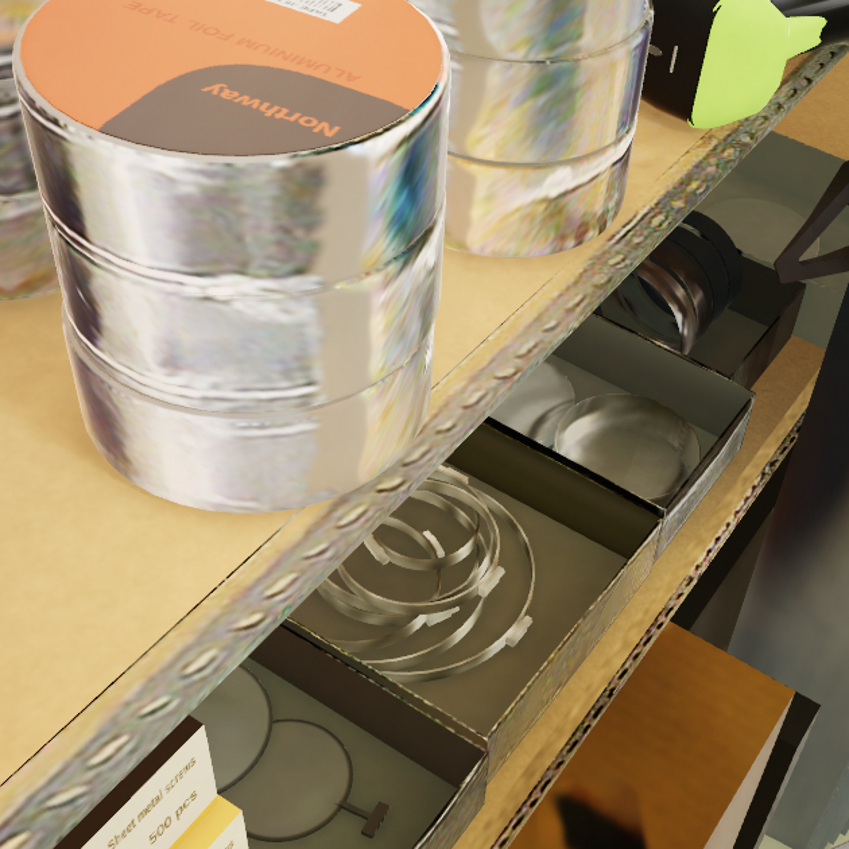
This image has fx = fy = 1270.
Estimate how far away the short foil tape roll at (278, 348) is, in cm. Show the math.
True size ≈ 12.4 cm
Opposite edges: (66, 311), (440, 299)
Size in the image = √((440 − 66)² + (311 − 299)²) = 374 px
Distance = focal length × true size ÷ size in the image = 1270 × 12.4 ÷ 374 = 42.1 cm
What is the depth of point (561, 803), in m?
1.104
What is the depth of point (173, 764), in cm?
66.5
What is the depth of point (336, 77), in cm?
39.4
